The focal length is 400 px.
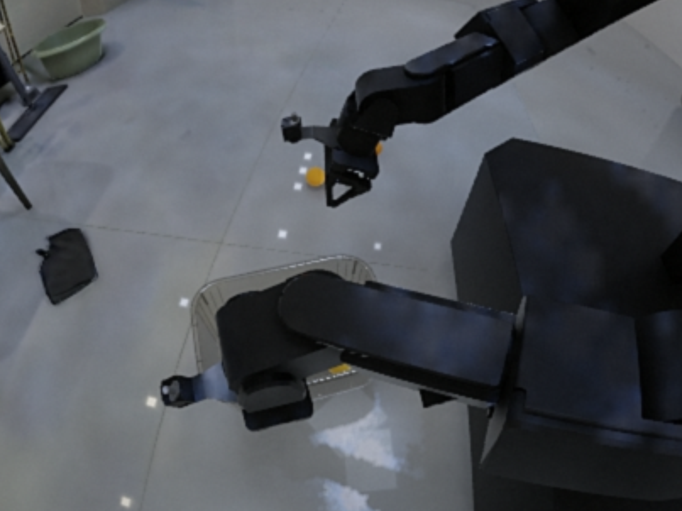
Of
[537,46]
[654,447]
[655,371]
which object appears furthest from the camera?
[537,46]

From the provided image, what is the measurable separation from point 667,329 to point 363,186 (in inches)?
16.26

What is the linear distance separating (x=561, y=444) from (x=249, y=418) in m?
0.27

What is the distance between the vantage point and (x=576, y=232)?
45.8 cm

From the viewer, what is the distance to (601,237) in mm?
457

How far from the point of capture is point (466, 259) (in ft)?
1.99

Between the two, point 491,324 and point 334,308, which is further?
point 334,308

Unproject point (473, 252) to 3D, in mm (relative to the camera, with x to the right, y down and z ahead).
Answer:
(200, -4, 576)

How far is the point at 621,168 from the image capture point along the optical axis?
577 millimetres

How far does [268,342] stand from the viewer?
0.854 ft

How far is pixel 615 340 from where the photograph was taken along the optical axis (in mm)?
193

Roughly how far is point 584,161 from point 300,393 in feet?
1.93

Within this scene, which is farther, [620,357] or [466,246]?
[466,246]

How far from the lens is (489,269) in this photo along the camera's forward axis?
49.8 cm

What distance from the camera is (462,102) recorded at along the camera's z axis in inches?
18.94

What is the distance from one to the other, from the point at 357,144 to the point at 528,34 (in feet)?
0.99

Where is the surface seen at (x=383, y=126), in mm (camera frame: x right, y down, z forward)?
(50, -160, 469)
